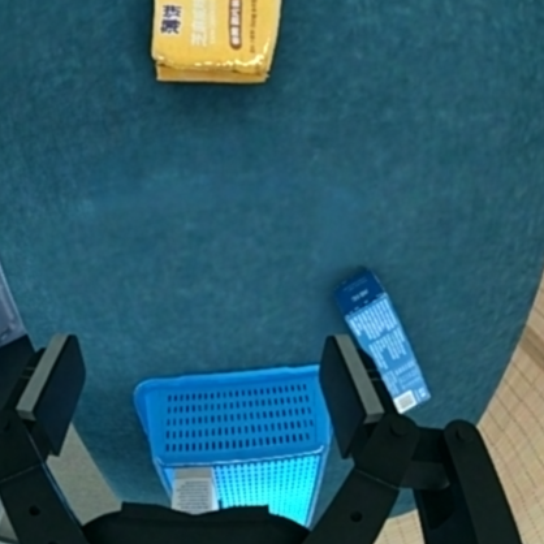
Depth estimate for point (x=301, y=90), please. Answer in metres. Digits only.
0.289
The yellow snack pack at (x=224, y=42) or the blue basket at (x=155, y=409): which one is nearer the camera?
yellow snack pack
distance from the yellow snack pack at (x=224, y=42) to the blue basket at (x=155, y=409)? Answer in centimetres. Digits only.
39.0
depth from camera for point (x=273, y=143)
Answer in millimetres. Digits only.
309
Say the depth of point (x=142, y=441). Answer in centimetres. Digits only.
48.2
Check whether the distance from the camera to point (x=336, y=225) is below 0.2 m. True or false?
false
